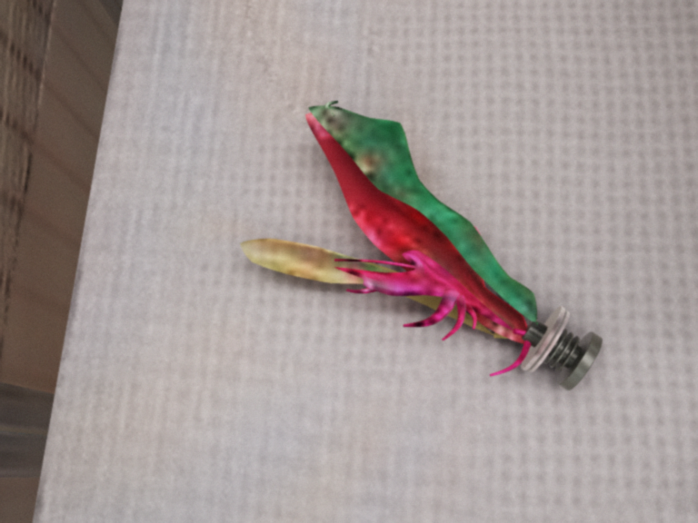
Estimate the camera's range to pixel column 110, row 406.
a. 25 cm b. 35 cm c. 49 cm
b. 35 cm
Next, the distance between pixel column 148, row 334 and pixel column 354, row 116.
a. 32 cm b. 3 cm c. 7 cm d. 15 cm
d. 15 cm
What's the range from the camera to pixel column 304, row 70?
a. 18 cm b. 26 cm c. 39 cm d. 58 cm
c. 39 cm
